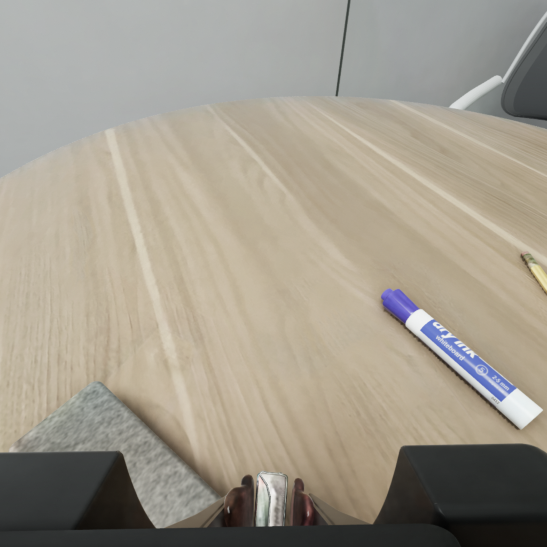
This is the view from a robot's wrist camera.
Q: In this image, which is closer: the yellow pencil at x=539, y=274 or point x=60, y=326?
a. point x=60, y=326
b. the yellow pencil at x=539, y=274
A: a.
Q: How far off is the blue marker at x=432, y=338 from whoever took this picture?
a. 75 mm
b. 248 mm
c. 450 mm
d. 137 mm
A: b.
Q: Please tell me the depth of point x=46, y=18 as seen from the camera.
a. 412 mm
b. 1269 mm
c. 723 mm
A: c.
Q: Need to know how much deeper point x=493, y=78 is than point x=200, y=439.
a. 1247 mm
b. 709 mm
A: b.
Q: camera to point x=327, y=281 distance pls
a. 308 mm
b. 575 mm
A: a.
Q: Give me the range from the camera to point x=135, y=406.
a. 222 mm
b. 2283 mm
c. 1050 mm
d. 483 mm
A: a.
